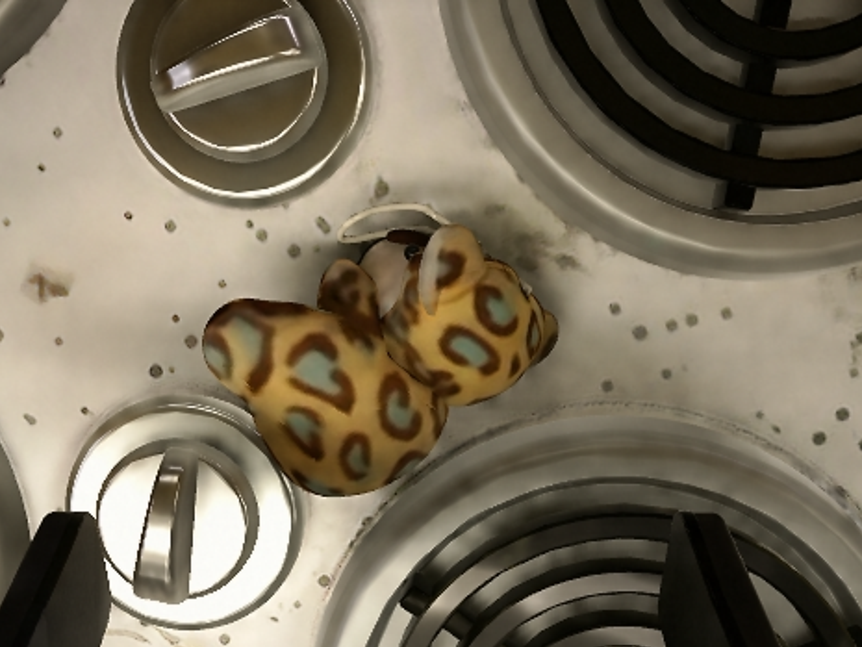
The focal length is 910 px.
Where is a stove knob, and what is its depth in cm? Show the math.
Pixel: (212, 97)
Opposite edges: (150, 81), (327, 81)
Size in the image = 327 - 150 = 177 px
Real size: about 3.4 cm
Distance = focal length * real size / size in the image = 910 * 3.4 / 177 = 17.5 cm
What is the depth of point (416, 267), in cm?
16.8
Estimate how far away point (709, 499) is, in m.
0.193
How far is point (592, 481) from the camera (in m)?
0.189
